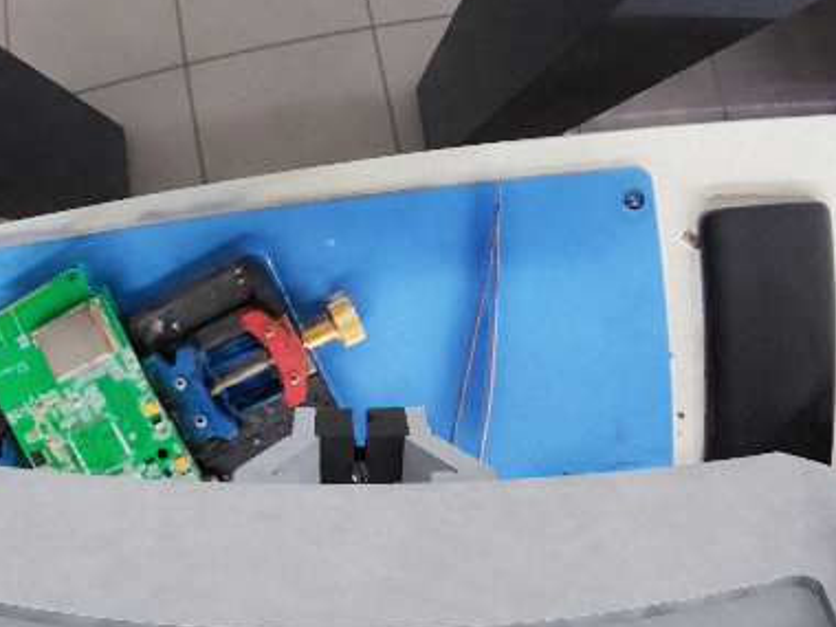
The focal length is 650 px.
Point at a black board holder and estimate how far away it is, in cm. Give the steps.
Position in the image: (163, 331)
Edge pixels: (163, 408), (351, 306)
Size in pixels = sqrt((351 - 163)**2 + (408 - 306)**2) = 214 px
Real size ~ 7.0 cm
Distance from the camera = focal length * real size / size in pixels = 650 * 7.0 / 214 = 21.3 cm
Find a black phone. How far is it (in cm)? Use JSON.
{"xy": [771, 410], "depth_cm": 22.1}
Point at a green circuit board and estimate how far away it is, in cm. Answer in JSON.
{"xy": [84, 401], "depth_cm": 20.5}
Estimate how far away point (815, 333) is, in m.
0.223
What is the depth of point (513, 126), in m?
0.698
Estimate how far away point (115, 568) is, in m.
0.089
